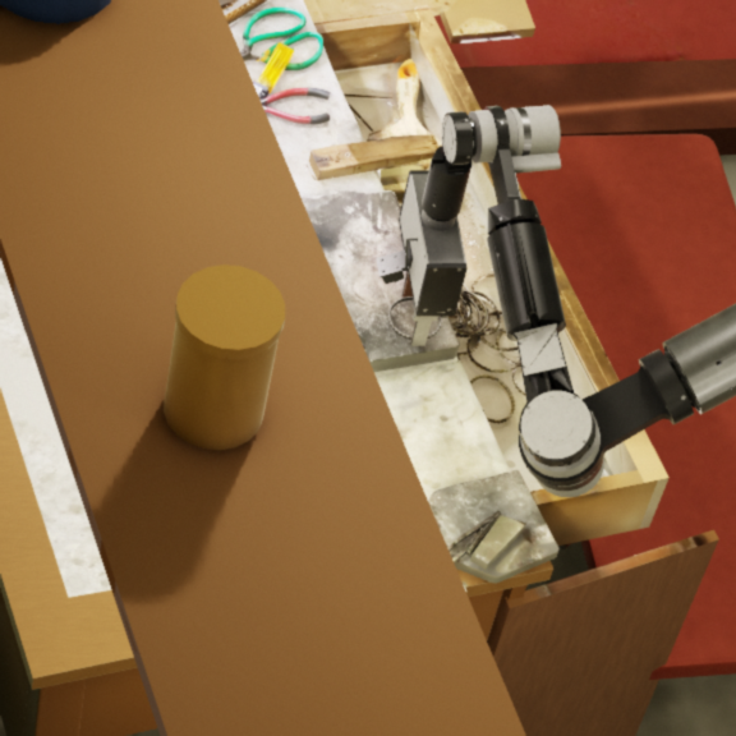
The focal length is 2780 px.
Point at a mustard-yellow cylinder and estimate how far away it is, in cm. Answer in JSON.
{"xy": [208, 371], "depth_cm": 211.7}
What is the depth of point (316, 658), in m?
2.09
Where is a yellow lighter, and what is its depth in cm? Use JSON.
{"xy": [263, 90], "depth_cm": 337.9}
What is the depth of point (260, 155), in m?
2.40
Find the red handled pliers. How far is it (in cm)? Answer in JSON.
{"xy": [289, 92], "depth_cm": 338.4}
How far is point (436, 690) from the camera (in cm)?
209.0
